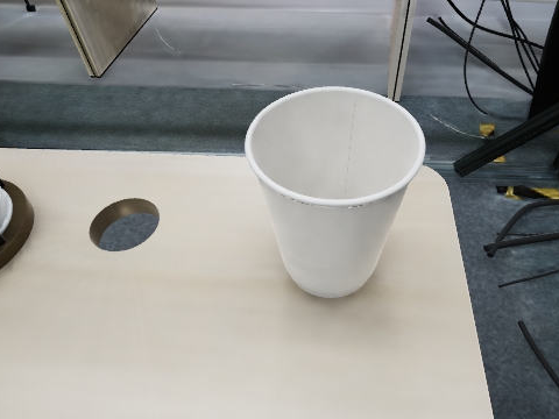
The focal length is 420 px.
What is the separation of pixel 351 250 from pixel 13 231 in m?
0.25

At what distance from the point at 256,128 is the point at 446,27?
1.52m

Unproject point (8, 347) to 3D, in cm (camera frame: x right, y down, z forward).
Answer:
(-16.6, 8.5, 26.8)

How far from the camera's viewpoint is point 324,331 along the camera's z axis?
25.8 centimetres

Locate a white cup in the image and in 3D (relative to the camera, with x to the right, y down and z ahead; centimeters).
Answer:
[312,151], at (2.1, -3.6, 26.2)

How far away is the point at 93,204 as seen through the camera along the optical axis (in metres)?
0.34

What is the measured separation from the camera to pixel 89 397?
0.24 m

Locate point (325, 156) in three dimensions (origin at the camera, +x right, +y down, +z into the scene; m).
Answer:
(0.029, -0.034, 0.265)

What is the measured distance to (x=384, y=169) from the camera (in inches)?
9.73

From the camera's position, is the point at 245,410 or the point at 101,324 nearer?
the point at 245,410

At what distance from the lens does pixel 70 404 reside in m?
0.24

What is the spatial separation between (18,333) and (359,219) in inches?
8.98

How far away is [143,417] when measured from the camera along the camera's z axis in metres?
0.23

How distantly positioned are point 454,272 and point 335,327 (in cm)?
9.1

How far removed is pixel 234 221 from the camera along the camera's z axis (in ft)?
1.05

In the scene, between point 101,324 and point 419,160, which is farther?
point 101,324

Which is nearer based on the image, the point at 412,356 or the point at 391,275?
the point at 412,356

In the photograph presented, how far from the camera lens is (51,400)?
244mm
